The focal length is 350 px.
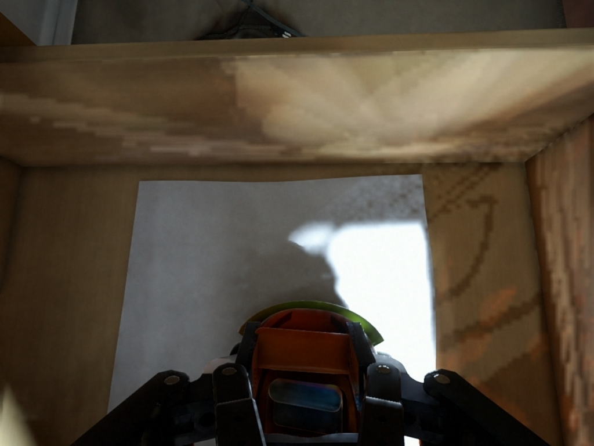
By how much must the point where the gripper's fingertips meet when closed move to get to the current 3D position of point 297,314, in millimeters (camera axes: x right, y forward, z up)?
(-4, 8, 10)

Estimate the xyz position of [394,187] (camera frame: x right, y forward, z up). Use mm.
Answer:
(71, 257, 26)

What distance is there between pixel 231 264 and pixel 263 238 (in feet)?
0.096

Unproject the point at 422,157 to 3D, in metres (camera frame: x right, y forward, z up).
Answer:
(0.090, 0.254, 0.047)

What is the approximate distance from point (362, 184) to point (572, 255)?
0.135 m

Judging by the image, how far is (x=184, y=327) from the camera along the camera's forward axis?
24.7 centimetres

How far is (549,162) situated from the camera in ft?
0.759

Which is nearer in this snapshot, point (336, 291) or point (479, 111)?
point (479, 111)

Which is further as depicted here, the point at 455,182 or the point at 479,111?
the point at 455,182

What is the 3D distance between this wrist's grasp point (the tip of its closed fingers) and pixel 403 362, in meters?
0.094

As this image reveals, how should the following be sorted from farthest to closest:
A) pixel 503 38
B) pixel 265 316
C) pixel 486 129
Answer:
pixel 486 129 → pixel 265 316 → pixel 503 38

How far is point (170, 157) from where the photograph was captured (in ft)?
0.855

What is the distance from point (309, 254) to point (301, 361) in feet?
0.341

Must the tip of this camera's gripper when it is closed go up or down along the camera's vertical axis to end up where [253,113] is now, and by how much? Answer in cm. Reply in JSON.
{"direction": "up", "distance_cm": 12.0}

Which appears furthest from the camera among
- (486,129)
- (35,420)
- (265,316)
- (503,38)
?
(35,420)

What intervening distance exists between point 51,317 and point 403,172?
27.9 cm

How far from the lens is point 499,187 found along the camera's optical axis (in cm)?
25.6

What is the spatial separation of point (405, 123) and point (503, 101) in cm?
5.0

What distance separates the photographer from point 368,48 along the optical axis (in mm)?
151

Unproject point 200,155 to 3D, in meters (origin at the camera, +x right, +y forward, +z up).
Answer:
(-0.071, 0.258, 0.049)

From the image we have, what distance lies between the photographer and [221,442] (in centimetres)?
9.0

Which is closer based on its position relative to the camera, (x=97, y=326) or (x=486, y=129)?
(x=486, y=129)

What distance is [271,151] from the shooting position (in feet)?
0.814

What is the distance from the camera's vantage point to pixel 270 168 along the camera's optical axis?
0.270 metres

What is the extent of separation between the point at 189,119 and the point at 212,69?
51 mm

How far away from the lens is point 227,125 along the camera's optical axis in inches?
8.44

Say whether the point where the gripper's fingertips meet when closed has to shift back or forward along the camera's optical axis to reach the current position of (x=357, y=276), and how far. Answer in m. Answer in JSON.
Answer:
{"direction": "forward", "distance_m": 0.072}
